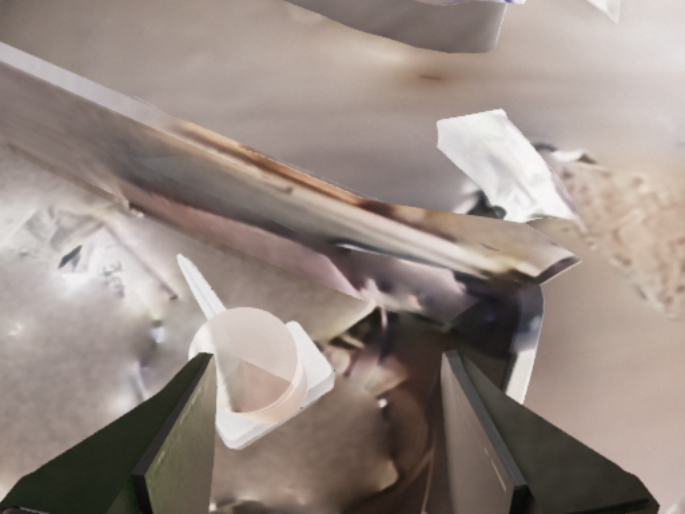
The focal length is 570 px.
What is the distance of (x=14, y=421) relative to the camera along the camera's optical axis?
0.272m

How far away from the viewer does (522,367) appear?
0.238m

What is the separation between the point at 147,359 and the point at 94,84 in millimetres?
147

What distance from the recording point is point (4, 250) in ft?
1.005

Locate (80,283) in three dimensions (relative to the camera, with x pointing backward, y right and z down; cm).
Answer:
(-30.1, -14.9, 1.9)

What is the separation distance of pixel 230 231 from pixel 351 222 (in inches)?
3.07

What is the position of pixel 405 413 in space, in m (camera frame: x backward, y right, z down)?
(-0.283, 0.032, 0.081)

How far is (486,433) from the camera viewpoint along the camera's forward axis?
0.117 metres

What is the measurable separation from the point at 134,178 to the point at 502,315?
205 millimetres

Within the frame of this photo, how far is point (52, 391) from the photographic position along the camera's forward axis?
279 millimetres

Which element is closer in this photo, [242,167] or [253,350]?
[253,350]

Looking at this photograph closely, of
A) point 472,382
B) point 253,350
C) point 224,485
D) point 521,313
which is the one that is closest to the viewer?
point 472,382

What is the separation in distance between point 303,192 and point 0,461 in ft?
0.743

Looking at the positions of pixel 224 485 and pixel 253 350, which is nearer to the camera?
pixel 253 350

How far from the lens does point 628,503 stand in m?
0.087

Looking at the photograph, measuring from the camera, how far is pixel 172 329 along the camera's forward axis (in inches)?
11.60

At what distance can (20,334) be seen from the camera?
289 millimetres
